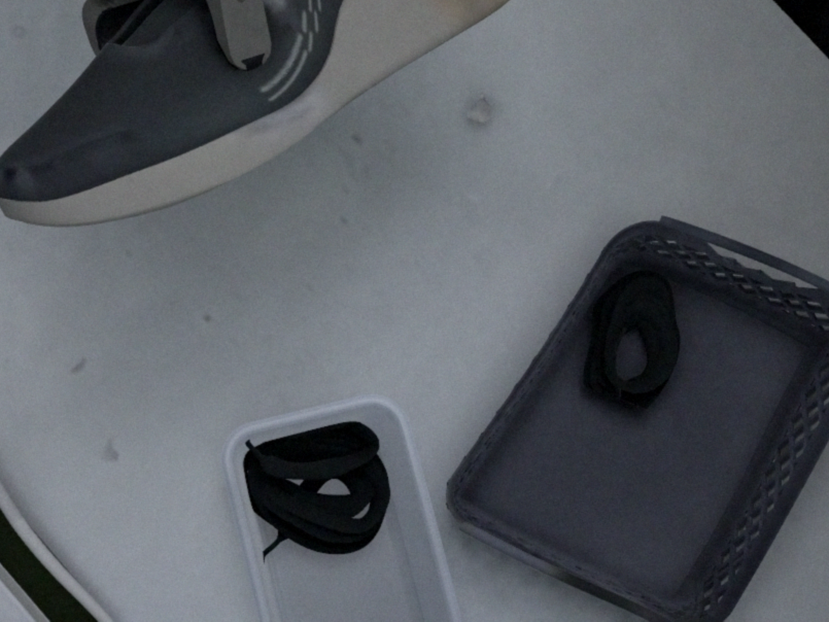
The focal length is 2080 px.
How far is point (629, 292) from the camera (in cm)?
111.9
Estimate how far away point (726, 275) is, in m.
1.103
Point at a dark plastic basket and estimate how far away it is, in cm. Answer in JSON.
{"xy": [601, 467], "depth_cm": 111.7}
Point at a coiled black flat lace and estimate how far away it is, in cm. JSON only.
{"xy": [305, 522], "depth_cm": 109.1}
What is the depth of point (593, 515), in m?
1.113
